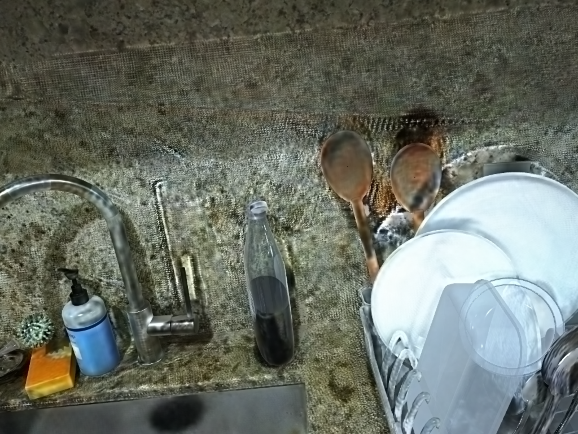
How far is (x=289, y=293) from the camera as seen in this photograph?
881mm

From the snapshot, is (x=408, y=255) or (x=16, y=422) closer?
(x=408, y=255)

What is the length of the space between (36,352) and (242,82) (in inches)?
22.57

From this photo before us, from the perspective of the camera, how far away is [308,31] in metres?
0.71

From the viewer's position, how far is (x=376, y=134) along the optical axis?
0.77 metres

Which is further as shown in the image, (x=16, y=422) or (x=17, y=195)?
(x=16, y=422)

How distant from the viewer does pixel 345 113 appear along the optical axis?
0.76 m

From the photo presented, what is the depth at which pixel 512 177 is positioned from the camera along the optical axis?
2.180ft

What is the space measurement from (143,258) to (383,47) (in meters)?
0.50

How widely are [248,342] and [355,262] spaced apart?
230 millimetres

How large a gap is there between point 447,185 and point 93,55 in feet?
1.83

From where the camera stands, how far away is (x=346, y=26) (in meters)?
0.70

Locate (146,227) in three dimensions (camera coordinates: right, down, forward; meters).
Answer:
(-0.230, 0.017, 0.827)

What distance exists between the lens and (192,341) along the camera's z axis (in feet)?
2.96

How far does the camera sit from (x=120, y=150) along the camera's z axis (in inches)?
30.46

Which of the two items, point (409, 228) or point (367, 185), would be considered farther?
point (409, 228)

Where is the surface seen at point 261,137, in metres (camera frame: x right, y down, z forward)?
(-0.041, -0.119, 0.768)
